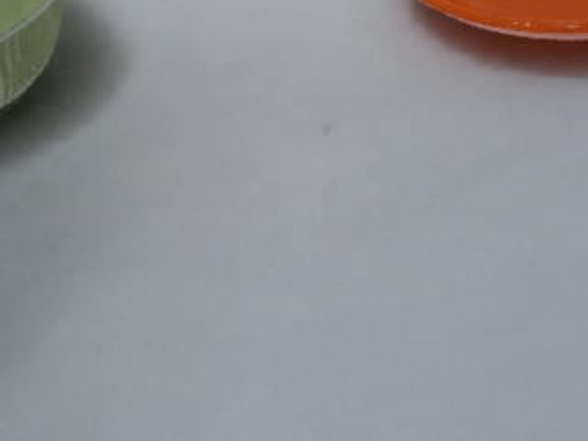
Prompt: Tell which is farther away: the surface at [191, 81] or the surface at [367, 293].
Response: The surface at [191, 81]

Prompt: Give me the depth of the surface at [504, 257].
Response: 17.0 cm

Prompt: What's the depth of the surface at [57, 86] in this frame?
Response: 28.6 cm

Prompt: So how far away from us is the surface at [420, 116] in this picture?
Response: 21.7 cm

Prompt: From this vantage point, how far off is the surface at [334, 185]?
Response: 20.6 cm

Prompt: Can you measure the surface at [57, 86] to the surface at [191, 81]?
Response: 5.6 cm

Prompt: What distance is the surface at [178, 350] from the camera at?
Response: 18.1 cm

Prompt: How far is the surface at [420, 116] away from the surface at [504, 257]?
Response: 6.5 cm

